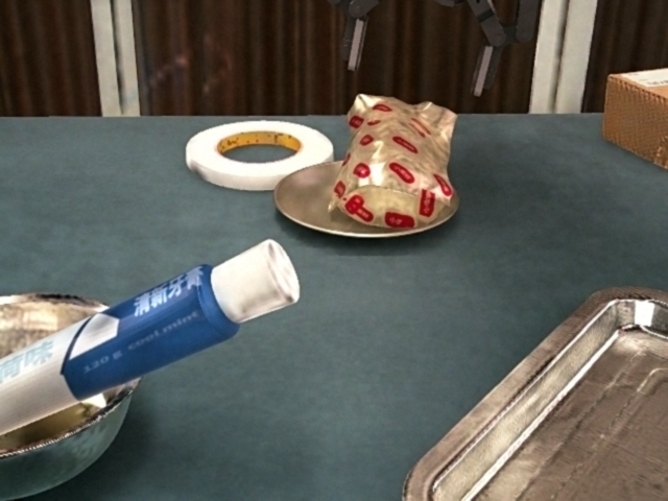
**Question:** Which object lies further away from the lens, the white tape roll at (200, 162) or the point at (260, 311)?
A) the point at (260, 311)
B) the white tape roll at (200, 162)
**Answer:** B

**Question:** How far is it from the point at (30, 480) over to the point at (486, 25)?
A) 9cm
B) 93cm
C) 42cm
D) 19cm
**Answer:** C

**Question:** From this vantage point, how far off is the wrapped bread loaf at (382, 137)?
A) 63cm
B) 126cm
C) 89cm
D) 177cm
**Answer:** A

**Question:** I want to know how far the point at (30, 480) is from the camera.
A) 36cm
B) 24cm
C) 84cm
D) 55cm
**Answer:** A

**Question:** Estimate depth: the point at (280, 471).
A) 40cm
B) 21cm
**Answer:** A

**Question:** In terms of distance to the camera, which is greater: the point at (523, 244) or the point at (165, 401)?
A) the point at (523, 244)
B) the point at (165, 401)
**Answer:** A

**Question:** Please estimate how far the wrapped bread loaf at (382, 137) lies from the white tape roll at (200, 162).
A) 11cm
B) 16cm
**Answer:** B

